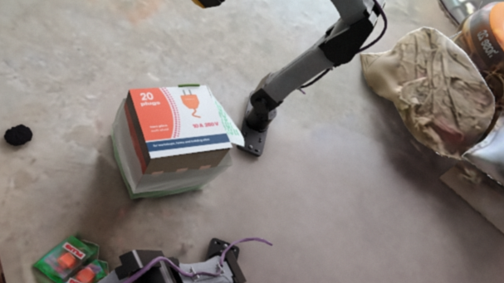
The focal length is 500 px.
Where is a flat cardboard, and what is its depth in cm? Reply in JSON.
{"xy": [489, 206], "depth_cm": 147.5}
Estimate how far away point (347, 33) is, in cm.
96.1
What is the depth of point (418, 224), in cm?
135.9
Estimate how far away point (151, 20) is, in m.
1.396
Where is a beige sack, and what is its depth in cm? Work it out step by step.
Position in the image: (445, 113)
Edge pixels: (394, 44), (479, 139)
Apparent size = sqrt((479 - 394)^2 + (139 - 44)^2) = 127 px
Actual size ≈ 38.3 cm
Distance from the camera = focal length * actual size / apparent size = 500 * 38.3 / 127 = 150.8 cm
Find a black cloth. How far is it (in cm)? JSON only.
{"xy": [19, 133], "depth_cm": 108.5}
